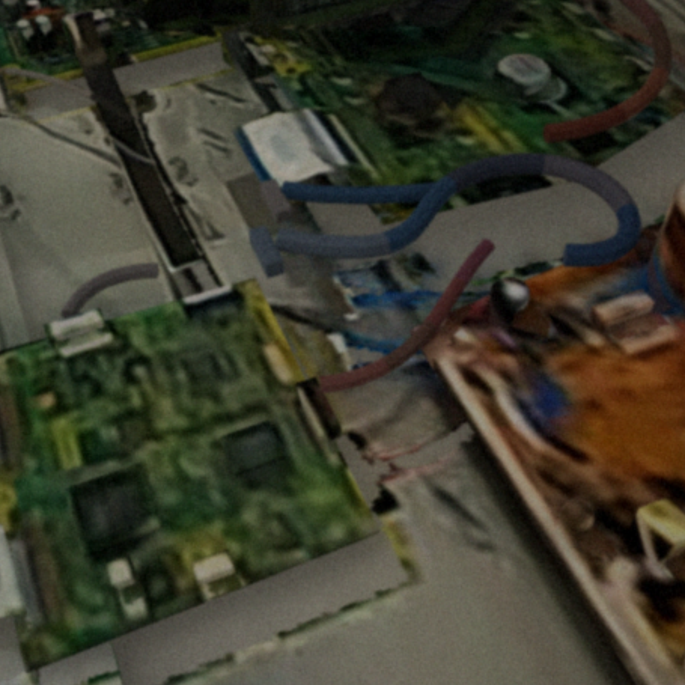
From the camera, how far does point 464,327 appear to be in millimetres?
334

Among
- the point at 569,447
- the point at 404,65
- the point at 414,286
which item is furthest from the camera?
the point at 404,65

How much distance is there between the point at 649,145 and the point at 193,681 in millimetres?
311

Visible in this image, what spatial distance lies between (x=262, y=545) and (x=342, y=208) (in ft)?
0.565

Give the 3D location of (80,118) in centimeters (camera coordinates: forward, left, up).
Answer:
(44.9, 13.0, 11.1)

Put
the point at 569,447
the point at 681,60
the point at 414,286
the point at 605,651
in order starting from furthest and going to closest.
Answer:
the point at 681,60 → the point at 414,286 → the point at 569,447 → the point at 605,651

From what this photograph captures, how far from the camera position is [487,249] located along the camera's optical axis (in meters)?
0.350

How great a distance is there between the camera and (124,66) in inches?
18.75

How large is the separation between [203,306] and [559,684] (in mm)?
181

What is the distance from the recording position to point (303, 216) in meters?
0.403

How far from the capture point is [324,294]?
0.373 metres

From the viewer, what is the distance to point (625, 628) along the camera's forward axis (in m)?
0.264

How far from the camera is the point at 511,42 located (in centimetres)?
43.9

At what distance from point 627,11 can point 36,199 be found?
1.079 ft

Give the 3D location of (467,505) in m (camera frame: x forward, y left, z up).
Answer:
(0.312, -0.042, -0.055)

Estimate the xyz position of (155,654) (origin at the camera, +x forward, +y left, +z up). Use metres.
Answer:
(0.281, 0.057, -0.095)

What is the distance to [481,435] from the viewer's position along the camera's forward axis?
30.5 cm

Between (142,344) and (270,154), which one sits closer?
(142,344)

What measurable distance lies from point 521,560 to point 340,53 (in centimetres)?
25.6

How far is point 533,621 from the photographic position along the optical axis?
287 mm

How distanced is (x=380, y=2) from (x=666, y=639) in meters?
0.323
